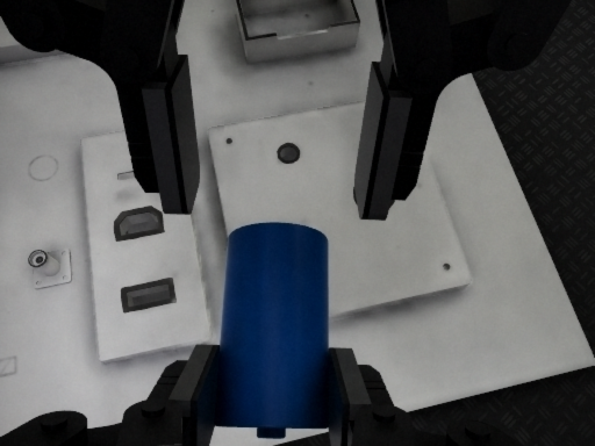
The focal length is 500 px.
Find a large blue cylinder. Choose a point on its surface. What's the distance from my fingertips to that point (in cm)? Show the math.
Where the fingertips would meet: pixel (273, 386), depth ≈ 14.6 cm
Large blue cylinder: pixel (258, 285), depth ≈ 14.5 cm
Forward = object depth - fingertip depth = 14.5 - 14.6 = -0.1 cm
Right of the fingertips ≈ -0.4 cm
Down from the fingertips ≈ -3.0 cm
Distance = sqrt(forward^2 + right^2 + down^2) = sqrt((-0.1)^2 + (-0.4)^2 + (-3.0)^2) = 3.0 cm
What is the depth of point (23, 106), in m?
0.28
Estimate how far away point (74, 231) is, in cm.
25.3
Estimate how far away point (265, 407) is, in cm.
13.2
